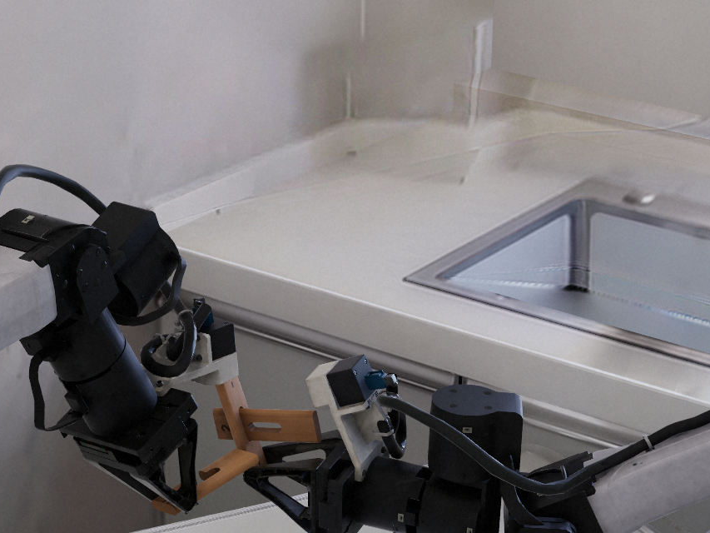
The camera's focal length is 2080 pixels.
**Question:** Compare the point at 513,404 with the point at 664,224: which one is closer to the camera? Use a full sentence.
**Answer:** Between the point at 664,224 and the point at 513,404, the nearer to the camera turns out to be the point at 513,404.

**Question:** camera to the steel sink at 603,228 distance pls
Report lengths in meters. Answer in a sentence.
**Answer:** The camera's distance to the steel sink at 603,228 comes out to 2.66 m.

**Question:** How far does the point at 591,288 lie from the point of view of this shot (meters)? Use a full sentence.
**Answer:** The distance between the lens and the point at 591,288 is 2.70 m.

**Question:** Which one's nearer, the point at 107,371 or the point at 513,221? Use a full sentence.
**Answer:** Between the point at 107,371 and the point at 513,221, the lens is nearest to the point at 107,371.

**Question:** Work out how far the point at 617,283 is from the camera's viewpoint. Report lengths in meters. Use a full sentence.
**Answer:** The z-distance from the camera to the point at 617,283 is 2.68 m.

